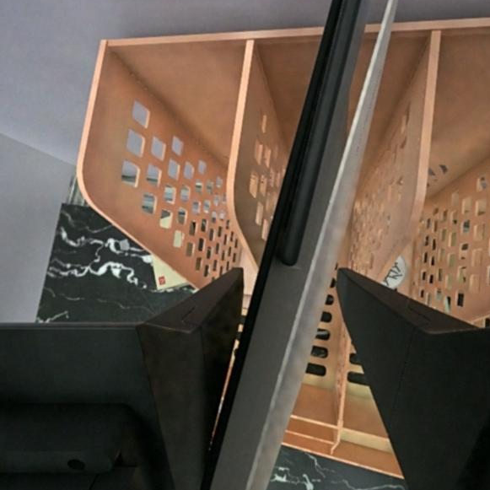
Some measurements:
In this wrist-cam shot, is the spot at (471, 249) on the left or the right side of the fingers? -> Right.
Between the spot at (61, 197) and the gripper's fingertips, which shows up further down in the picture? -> The gripper's fingertips.
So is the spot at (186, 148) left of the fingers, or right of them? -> Left.
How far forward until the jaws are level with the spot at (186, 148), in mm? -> 140 millimetres.
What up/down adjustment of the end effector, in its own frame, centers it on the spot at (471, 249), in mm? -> Down by 26 millimetres.
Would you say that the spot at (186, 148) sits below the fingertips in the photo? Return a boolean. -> False.
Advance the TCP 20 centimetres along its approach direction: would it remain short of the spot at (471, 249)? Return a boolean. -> False
